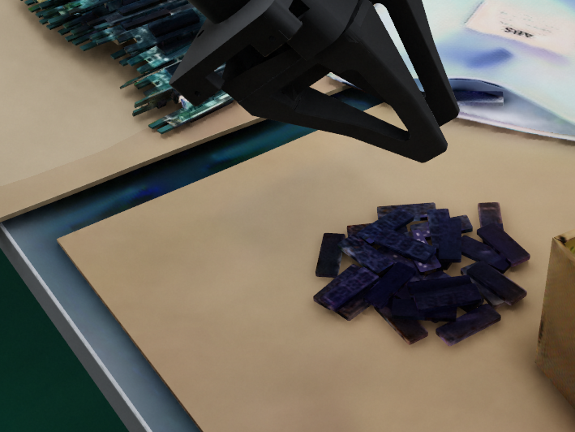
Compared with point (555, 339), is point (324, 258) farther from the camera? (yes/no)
yes
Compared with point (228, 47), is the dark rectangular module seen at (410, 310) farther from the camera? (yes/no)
yes
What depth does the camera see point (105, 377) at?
~53.2 centimetres
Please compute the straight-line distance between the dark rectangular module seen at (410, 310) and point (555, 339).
~7.0 centimetres
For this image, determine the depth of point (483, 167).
~61.0 centimetres
